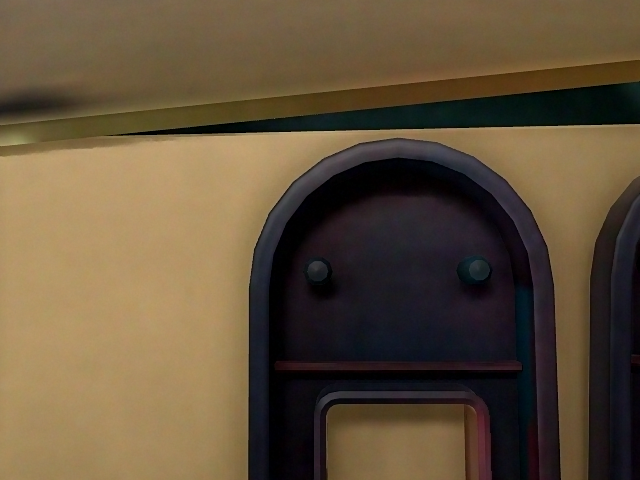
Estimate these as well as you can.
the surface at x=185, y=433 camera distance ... 10.0 centimeters
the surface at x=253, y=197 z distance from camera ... 10.2 centimeters
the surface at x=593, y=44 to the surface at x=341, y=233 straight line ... 5.6 centimeters
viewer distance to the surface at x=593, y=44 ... 10.1 centimeters
